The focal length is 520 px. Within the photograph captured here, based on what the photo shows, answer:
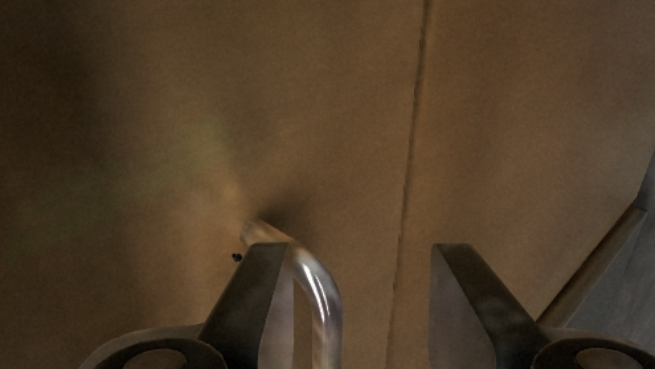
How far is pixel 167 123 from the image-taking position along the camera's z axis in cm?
11.4

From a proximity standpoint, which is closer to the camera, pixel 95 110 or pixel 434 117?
pixel 95 110

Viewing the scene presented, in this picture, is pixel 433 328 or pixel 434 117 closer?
pixel 433 328

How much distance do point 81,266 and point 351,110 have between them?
8.6 cm

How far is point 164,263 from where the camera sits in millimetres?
127

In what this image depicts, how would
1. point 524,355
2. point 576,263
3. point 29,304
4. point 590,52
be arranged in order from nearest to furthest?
point 524,355
point 29,304
point 590,52
point 576,263

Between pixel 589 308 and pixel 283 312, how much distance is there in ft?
2.059

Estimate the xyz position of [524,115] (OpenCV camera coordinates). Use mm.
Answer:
(105, -36, 276)

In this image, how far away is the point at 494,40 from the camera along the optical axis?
0.218 metres

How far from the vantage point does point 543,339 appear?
52mm

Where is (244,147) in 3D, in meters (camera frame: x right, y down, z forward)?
(-0.021, -0.009, 0.133)

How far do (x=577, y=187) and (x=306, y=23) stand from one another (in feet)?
1.193

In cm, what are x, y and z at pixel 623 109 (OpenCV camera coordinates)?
(25.6, -6.5, 44.8)

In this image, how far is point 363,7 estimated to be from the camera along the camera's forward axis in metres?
0.147

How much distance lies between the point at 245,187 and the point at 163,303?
1.40 inches

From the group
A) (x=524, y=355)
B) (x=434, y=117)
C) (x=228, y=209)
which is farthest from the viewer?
(x=434, y=117)

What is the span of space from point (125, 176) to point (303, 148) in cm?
5.4

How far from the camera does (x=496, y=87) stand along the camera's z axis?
0.237 meters

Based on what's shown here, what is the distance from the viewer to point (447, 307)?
0.241ft

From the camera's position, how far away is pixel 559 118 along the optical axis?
32.2 cm

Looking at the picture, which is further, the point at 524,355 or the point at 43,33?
the point at 43,33

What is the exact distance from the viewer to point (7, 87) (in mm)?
89

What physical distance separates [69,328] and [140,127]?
0.152 feet
